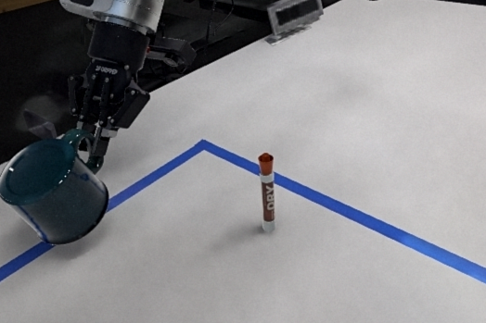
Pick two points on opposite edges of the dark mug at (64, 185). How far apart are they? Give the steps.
Physical size ≈ 13.2 cm
Edges: (27, 146), (100, 222)
Size in the image = √((100 − 27)² + (222 − 146)²) = 105 px
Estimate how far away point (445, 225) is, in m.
0.59
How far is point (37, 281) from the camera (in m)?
0.55
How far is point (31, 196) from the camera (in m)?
0.50
